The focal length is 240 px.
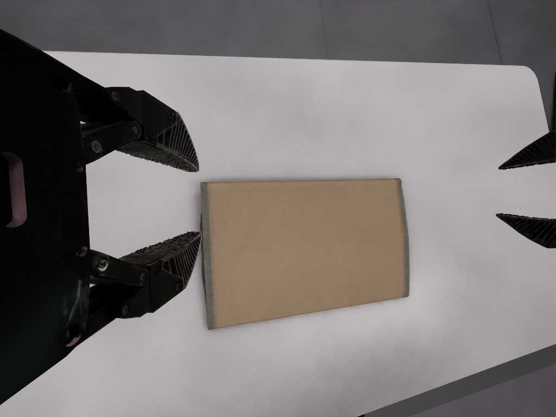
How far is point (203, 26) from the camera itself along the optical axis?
47.91 inches

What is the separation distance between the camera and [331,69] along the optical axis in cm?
43.0

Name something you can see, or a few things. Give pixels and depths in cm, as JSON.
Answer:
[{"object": "brown fabric", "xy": [259, 238], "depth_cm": 34.8}]

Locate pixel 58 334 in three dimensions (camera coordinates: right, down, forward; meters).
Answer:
(-0.057, 0.033, 0.063)

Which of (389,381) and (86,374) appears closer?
(86,374)

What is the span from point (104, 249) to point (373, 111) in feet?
1.601

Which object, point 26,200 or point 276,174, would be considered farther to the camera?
point 276,174

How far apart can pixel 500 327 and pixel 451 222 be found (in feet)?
0.731

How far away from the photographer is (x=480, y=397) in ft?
4.388

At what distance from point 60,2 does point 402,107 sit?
1.556 m

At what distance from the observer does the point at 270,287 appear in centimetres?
35.3

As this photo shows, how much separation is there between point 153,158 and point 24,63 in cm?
10.1

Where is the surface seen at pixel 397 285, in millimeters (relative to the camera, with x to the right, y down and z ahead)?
(202, 130, 405)

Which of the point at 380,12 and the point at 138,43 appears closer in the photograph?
the point at 138,43

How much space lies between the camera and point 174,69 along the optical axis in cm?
36.7

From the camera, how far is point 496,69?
525 millimetres

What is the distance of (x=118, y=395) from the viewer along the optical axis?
0.311 metres

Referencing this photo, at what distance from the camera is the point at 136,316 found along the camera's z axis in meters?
0.109
